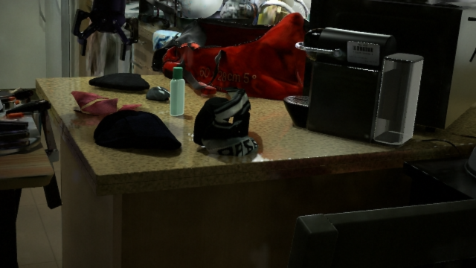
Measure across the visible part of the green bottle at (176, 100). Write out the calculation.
Real size ~ 8.9 cm
Edges: (176, 116), (177, 79)
Size in pixels = sqrt((177 - 176)**2 + (116 - 79)**2) = 37 px
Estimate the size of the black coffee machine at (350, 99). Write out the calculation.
Real size ~ 23.5 cm
Edges: (343, 138), (363, 32)
Size in pixels = sqrt((363 - 343)**2 + (138 - 32)**2) = 108 px
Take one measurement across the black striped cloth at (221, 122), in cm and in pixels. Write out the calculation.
Real size ~ 12.8 cm
Edges: (217, 96), (228, 155)
Size in pixels = sqrt((228 - 217)**2 + (155 - 96)**2) = 60 px
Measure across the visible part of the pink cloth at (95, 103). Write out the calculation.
Real size ~ 10.0 cm
Edges: (75, 99), (116, 108)
Size in pixels = sqrt((116 - 75)**2 + (108 - 99)**2) = 42 px
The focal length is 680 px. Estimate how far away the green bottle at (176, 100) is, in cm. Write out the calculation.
Distance = focal length * real size / size in pixels = 680 * 8.9 / 37 = 163.6 cm
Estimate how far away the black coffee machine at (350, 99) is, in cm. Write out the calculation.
Distance = focal length * real size / size in pixels = 680 * 23.5 / 108 = 148.0 cm
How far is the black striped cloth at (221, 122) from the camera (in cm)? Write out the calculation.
Distance = focal length * real size / size in pixels = 680 * 12.8 / 60 = 145.1 cm
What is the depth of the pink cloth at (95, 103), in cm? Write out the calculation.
Distance = focal length * real size / size in pixels = 680 * 10.0 / 42 = 161.9 cm
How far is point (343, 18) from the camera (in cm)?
161.6
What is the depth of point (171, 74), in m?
2.04
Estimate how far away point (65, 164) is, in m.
1.94
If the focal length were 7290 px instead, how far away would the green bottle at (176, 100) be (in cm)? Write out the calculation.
Distance = focal length * real size / size in pixels = 7290 * 8.9 / 37 = 1753.5 cm
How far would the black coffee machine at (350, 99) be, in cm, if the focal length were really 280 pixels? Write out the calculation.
Distance = focal length * real size / size in pixels = 280 * 23.5 / 108 = 60.9 cm
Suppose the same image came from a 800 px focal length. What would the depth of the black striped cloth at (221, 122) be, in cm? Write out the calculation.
Distance = focal length * real size / size in pixels = 800 * 12.8 / 60 = 170.7 cm
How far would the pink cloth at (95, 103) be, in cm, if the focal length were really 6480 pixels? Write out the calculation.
Distance = focal length * real size / size in pixels = 6480 * 10.0 / 42 = 1542.9 cm
